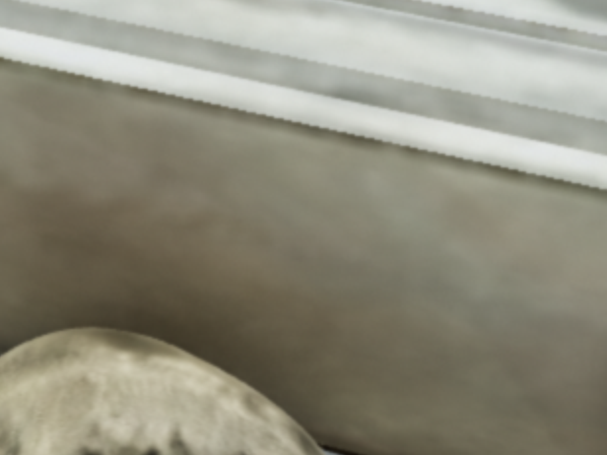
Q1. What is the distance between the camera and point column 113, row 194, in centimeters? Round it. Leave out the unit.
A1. 14

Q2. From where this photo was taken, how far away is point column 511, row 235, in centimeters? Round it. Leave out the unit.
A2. 13

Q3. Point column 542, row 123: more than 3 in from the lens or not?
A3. yes

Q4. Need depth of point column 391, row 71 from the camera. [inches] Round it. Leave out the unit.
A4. 5

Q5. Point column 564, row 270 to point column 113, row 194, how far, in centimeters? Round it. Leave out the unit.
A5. 5

